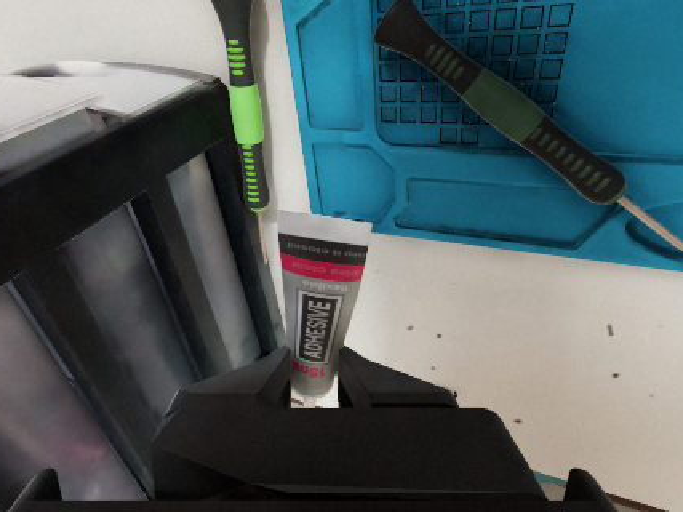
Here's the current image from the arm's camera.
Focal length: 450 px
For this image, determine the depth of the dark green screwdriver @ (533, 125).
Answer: 15.2 cm.
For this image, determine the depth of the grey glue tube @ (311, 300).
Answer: 14.3 cm.
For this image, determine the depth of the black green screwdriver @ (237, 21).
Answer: 17.2 cm.
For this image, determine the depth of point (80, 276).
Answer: 16.0 cm.
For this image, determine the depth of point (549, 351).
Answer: 22.3 cm.
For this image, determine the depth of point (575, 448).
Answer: 25.4 cm.
